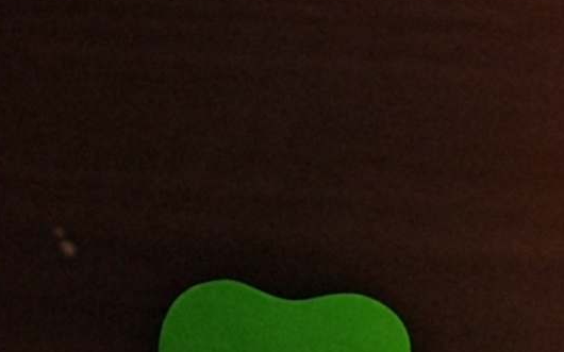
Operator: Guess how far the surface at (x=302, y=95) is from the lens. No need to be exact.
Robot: ~0.19 metres.
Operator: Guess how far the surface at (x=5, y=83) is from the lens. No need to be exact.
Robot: ~0.20 metres.
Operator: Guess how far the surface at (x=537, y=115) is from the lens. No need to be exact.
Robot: ~0.19 metres.
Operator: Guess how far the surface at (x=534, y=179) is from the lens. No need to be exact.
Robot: ~0.19 metres.
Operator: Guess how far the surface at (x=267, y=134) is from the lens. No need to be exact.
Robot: ~0.19 metres.
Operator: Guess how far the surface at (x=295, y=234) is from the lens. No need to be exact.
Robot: ~0.18 metres.
